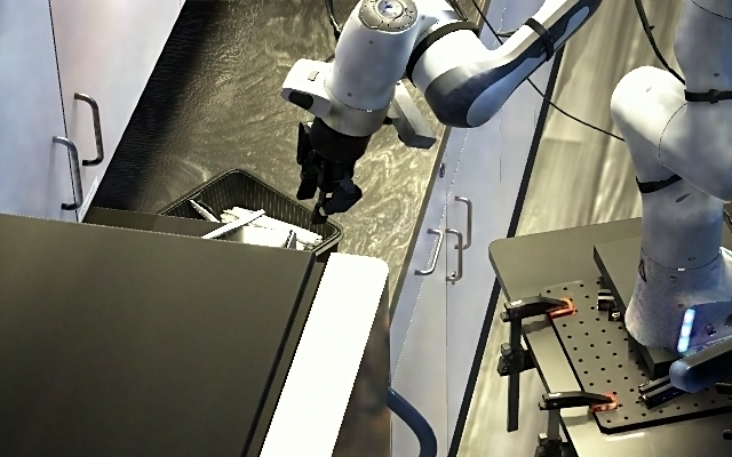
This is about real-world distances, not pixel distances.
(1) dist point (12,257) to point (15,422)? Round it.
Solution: Around 0.2 m.
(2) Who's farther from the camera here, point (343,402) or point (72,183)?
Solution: The farther one is point (72,183).
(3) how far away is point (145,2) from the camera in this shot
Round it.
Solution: Roughly 3.3 m.
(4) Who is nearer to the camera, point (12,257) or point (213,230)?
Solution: That's point (12,257).
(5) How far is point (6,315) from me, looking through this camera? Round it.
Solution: Estimated at 2.3 m.
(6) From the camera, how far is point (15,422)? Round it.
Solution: It's about 2.2 m away.
